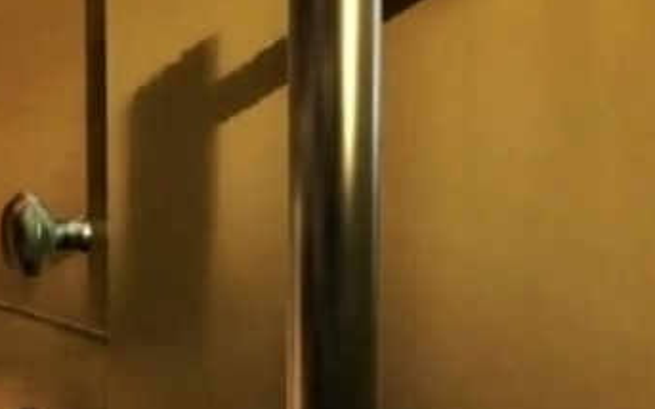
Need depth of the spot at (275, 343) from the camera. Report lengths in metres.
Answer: That's 0.120 metres.
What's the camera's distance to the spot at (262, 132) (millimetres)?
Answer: Approximately 124 millimetres.
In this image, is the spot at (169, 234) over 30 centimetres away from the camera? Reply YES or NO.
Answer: NO
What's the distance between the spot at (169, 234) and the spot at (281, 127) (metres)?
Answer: The distance is about 0.047 metres.
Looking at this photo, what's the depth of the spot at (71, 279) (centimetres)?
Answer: The camera is 21.2 centimetres from the spot at (71, 279).
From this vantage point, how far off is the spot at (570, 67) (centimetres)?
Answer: The depth is 8.4 centimetres.
